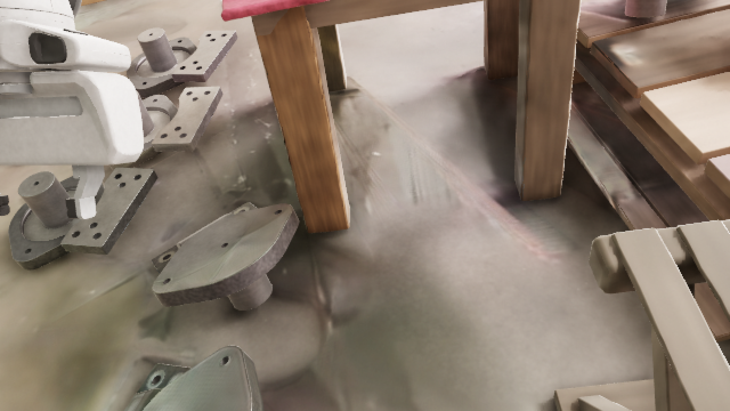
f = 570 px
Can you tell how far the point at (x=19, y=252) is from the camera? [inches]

30.2 inches, roughly.

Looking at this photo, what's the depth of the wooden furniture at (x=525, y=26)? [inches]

The depth is 22.8 inches.

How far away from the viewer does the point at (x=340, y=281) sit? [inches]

It's 26.8 inches away.

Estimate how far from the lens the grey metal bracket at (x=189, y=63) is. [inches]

It's roughly 39.8 inches from the lens.

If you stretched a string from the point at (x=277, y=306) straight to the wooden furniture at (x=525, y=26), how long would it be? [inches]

approx 16.1 inches

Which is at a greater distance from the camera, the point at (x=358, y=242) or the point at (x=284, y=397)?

The point at (x=358, y=242) is further.

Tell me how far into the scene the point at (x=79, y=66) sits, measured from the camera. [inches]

Around 17.4 inches.

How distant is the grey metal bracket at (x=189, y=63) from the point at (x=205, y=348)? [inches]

Best guess: 22.3 inches.

